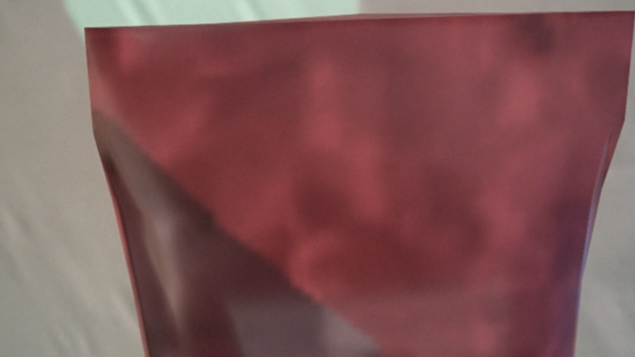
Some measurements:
What is the depth value of the surface at <580, 109>? Use inches. Round it. Don't use digits.
three inches
Quick one: depth of the surface at <210, 299>? Use inches. Round it. Don't use digits.
three inches
What's the range from the camera to the surface at <280, 169>? Use inches. Round it. Don't use digits.
three inches
What distance is the wafer packet at pixel <384, 301> from the camera at? Use inches. Round it. Don't use digits.
three inches
